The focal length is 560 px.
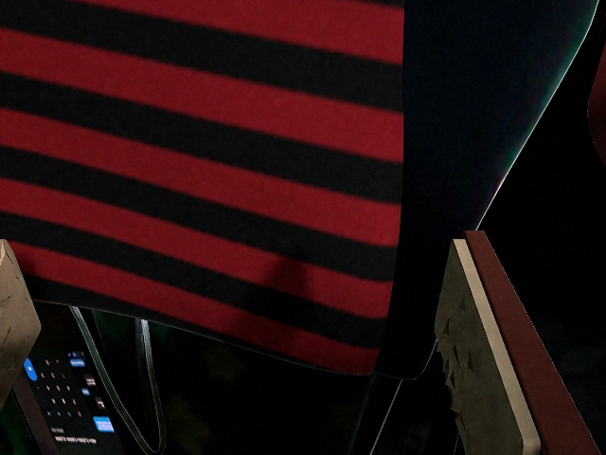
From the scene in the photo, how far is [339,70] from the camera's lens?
5.76 inches

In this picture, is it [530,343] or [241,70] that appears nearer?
[530,343]

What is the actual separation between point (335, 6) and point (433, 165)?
0.048 metres

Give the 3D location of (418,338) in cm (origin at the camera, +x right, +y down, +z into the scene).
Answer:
(3.6, 3.5, 17.4)

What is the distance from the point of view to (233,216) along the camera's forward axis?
0.171 m

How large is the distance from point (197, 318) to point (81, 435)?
17.1 cm

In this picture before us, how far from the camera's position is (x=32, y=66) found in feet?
0.566

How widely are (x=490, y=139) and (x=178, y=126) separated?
3.46 inches

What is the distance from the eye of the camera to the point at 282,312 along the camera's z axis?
18.2 centimetres

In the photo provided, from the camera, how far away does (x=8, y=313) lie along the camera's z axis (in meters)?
0.095

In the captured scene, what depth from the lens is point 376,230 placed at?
15.9 centimetres

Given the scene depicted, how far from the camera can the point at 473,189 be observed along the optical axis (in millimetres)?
149

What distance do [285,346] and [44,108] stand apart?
4.31 inches

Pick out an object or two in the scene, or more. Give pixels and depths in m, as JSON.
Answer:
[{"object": "white charging cable", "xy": [133, 427], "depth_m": 0.291}]

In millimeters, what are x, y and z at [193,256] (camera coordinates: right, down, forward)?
(-36, 10, 184)

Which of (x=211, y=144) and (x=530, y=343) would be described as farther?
(x=211, y=144)

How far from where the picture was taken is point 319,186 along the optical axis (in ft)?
0.520

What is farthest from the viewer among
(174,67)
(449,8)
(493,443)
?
(174,67)
